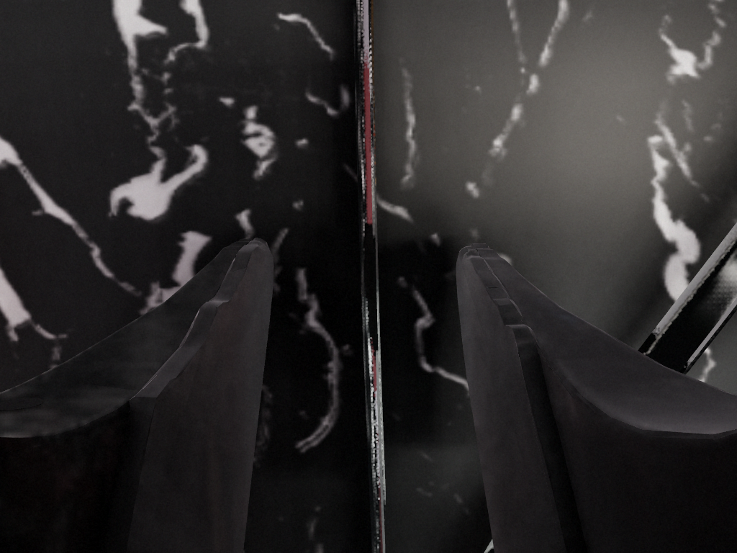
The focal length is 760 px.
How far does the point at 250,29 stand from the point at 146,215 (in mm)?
44

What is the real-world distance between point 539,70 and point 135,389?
0.108 meters

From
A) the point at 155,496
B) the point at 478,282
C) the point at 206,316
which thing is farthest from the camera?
the point at 478,282

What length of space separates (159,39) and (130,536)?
0.113m

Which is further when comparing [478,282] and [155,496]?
[478,282]

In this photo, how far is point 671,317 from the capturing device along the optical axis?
0.156 m

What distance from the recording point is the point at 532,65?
0.504 ft

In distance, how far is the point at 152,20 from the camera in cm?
15.3

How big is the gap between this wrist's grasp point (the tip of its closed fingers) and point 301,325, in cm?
3.2

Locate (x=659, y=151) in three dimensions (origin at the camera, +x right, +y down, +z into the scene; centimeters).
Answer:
(6.0, -2.6, 15.6)

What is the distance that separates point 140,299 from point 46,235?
0.024 meters

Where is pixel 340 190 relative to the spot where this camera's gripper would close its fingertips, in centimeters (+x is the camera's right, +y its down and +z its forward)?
(-0.4, -1.1, 1.8)

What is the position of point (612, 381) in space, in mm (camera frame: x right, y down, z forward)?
(27, 11, 83)

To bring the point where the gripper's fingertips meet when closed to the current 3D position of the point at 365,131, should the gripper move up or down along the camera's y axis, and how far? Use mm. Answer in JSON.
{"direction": "up", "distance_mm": 18}

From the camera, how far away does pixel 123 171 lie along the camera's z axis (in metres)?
0.159

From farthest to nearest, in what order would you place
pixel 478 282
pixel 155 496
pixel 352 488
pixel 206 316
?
1. pixel 352 488
2. pixel 478 282
3. pixel 206 316
4. pixel 155 496

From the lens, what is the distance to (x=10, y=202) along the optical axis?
0.160m

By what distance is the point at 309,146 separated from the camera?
157 mm

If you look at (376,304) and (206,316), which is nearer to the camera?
(206,316)

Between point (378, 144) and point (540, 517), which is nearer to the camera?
point (540, 517)

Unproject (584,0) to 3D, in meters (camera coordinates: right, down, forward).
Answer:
(0.043, -0.055, 0.151)

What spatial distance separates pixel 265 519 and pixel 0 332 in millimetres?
71

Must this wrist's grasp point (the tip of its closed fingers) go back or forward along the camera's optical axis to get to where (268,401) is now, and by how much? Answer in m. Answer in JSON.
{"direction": "forward", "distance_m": 0.026}

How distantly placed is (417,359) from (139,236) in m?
0.065

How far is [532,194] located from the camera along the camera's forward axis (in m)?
0.158

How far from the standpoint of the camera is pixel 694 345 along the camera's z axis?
14.5 cm

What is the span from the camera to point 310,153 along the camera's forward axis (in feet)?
0.517
